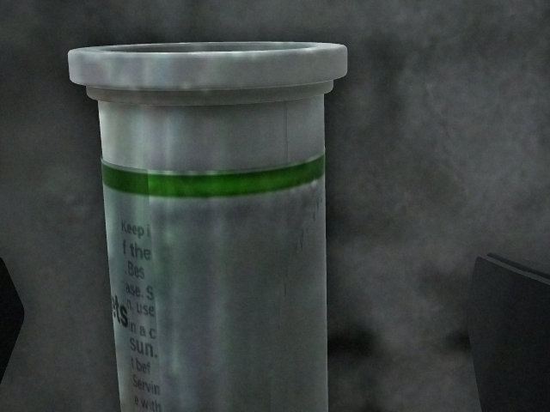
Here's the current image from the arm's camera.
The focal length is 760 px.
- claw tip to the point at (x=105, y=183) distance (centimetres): 2
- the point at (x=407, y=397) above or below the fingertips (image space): below
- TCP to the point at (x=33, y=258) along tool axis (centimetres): 2
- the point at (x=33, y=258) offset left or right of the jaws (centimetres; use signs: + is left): +4
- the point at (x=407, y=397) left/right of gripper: right
